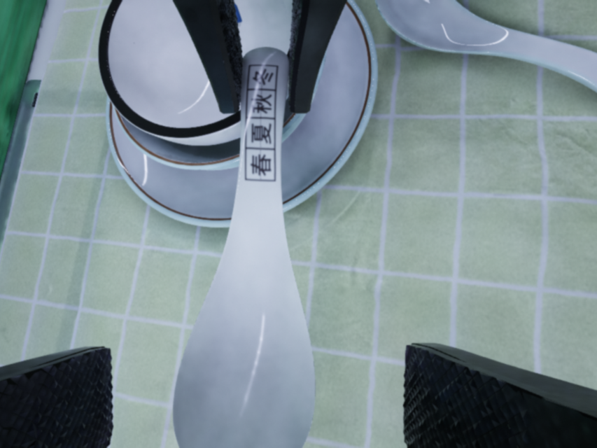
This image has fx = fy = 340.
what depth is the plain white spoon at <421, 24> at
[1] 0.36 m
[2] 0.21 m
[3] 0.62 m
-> 2
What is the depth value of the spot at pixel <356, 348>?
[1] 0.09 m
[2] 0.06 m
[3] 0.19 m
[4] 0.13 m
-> 3
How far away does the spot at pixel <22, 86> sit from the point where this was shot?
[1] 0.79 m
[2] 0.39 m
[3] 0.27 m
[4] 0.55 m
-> 3
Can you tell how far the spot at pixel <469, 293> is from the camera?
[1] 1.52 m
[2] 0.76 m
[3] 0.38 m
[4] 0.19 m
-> 4
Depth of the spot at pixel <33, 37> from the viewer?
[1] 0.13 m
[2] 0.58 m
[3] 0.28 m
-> 3
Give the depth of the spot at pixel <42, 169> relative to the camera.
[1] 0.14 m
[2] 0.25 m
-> 2
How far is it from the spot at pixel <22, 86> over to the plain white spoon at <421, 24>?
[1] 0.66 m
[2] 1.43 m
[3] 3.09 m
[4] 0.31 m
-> 4
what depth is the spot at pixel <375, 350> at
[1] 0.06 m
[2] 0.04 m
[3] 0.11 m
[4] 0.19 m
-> 4
